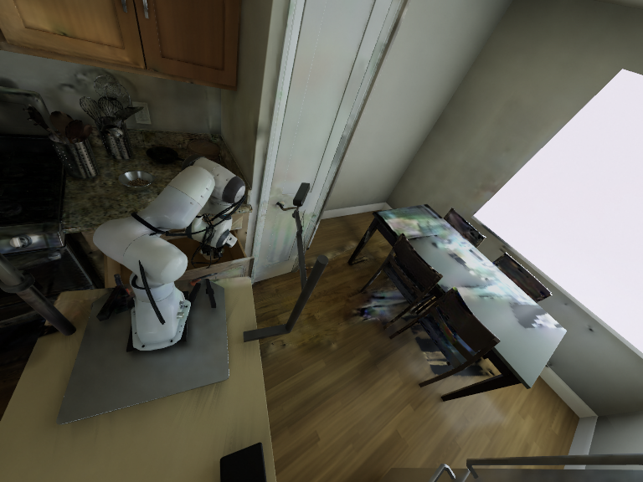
how far away is the chair at 439,320 from the camera in this shot
Answer in metres. 1.62
Taking depth into account, what's the distance between the black stove cooktop at 54,191 and the silver utensil holder at 68,156 in metres? 0.16
Where along the depth axis is point 106,81, counting from the camera in metres? 1.13
What's the distance from my viewpoint to the silver utensil holder at 68,156 in metres? 1.00
Kindly provide the distance between the silver metal bowl at 136,174 and the chair at 439,320. Answer in metres. 2.05
dist point 383,316 to point 288,122 in metres? 1.86
